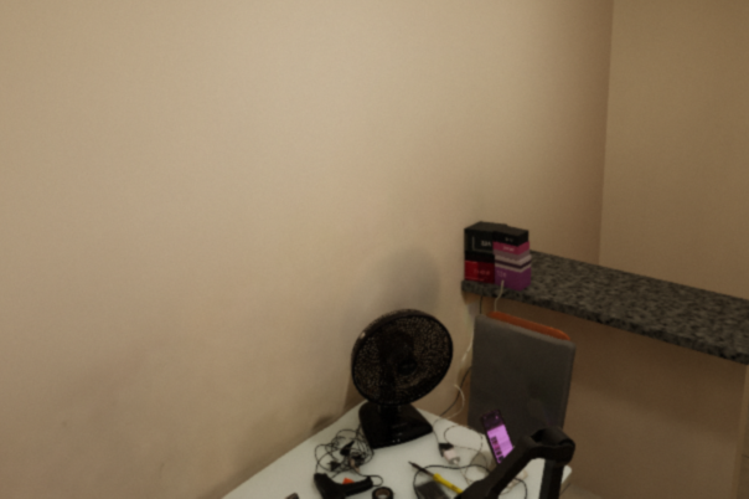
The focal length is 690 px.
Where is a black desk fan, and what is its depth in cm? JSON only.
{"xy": [413, 346], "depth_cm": 222.1}
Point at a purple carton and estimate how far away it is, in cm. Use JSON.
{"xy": [505, 267], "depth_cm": 294.0}
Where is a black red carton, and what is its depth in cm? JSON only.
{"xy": [480, 240], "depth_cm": 297.2}
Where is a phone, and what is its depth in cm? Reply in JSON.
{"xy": [491, 420], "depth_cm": 219.0}
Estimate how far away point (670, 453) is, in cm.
290.5
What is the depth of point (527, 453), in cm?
167.7
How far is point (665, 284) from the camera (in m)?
2.94
